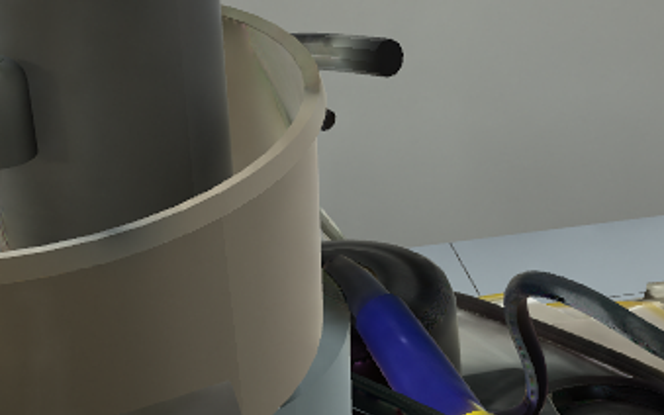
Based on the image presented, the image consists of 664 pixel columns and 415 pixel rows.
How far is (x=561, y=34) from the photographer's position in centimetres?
210.0

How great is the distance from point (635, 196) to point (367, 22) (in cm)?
53.8

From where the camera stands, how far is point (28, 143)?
0.168 m

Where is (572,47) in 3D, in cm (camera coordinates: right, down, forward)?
(35.9, -23.8, 211.3)

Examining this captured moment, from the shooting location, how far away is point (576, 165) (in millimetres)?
2202

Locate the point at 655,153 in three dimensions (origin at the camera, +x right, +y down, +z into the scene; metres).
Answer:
(0.505, -0.084, 2.218)

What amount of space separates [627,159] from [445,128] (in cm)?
30.5

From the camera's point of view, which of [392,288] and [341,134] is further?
[341,134]

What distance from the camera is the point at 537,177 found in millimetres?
2198

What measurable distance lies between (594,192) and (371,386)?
2.038m

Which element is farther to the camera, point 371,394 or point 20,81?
point 371,394

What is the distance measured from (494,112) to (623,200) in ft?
0.905

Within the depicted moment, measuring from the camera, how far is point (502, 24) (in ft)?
6.810

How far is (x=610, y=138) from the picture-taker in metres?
2.191

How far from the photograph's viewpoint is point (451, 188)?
7.149ft

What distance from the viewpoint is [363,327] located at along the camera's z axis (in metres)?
0.361

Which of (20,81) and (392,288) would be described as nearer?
(20,81)

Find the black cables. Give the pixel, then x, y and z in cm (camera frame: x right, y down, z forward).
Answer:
(645, 370), at (10.2, 5.3, 46.5)
